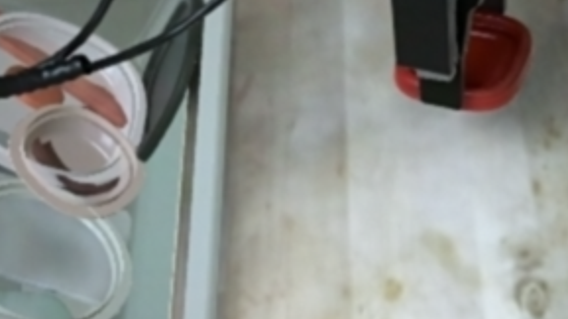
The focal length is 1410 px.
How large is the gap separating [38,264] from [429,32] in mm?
285

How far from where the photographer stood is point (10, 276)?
2.602 ft

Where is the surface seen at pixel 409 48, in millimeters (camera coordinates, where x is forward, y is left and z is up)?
(663, -59, 52)

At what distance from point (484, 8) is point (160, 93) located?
233 mm

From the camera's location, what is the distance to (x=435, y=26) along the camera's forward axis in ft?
2.12

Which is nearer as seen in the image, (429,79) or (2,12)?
(429,79)

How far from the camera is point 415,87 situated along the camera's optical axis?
2.398 ft

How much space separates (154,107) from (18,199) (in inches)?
4.65

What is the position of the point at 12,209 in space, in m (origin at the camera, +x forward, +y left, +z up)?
(0.824, 0.159, -0.029)

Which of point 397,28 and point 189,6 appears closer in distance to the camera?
point 397,28

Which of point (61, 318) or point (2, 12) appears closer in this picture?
point (61, 318)

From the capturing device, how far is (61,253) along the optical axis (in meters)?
0.82

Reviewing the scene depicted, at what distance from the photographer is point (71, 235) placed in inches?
32.65

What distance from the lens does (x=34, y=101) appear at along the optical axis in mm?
887

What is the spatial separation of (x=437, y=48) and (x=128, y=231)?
271 mm

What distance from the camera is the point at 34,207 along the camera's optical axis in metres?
0.83

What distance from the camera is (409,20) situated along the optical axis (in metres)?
0.65

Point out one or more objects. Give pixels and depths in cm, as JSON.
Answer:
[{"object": "lid", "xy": [61, 262], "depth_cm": 81.3}]
